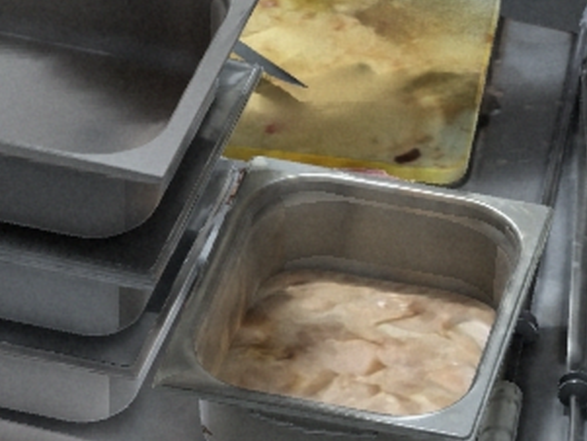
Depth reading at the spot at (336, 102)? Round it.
About 4.6 meters from the camera.

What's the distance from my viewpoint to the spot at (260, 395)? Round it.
The camera is 4.1 meters from the spot at (260, 395).

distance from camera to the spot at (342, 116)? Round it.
That's 4.6 meters.

